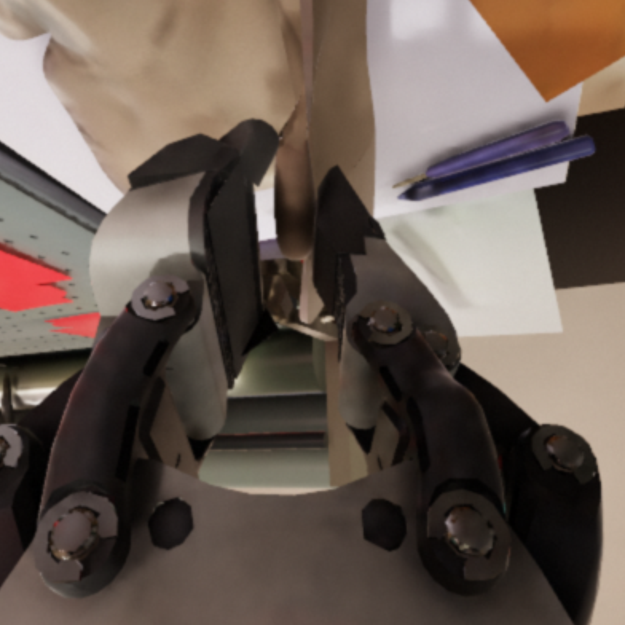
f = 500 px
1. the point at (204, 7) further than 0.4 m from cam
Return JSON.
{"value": false}
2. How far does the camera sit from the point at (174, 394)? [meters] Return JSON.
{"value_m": 0.094}
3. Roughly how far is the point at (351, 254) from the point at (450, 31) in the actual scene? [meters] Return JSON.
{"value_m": 0.137}
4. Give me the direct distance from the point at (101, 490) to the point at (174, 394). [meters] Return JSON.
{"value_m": 0.033}
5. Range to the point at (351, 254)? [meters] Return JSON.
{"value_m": 0.104}
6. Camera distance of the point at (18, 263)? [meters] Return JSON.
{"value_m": 0.395}
